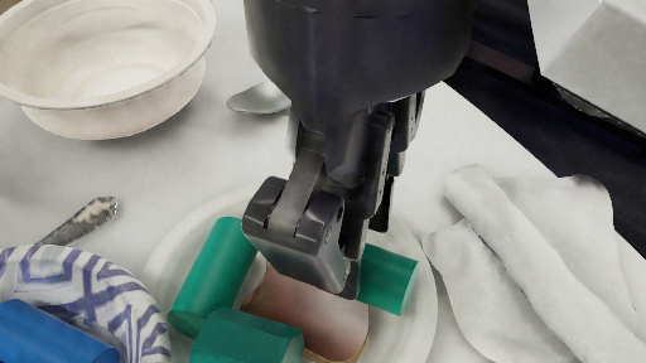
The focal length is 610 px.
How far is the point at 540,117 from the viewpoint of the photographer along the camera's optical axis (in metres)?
1.535

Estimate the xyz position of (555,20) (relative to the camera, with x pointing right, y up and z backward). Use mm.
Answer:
(47, 33, -123)

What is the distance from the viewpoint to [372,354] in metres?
0.296

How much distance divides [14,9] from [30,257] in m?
0.209

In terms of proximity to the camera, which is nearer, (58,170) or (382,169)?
(382,169)

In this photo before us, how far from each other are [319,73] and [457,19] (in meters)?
0.042

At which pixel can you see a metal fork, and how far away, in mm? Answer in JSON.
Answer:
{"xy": [75, 227], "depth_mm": 359}

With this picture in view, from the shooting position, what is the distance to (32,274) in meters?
0.302

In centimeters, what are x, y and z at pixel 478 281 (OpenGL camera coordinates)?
(8.2, -5.3, -31.9)

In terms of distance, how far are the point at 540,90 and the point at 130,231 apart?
1337mm

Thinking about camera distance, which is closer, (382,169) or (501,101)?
(382,169)

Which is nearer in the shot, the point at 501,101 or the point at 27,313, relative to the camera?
the point at 27,313

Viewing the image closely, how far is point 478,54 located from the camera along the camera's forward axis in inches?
63.48

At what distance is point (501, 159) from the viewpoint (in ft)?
1.275

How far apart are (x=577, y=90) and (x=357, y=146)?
0.299 feet

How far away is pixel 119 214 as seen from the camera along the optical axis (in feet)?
1.207

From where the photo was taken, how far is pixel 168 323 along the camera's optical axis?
0.997ft

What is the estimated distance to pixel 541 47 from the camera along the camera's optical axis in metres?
0.127

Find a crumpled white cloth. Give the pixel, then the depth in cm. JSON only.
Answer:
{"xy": [577, 271], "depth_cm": 32.2}
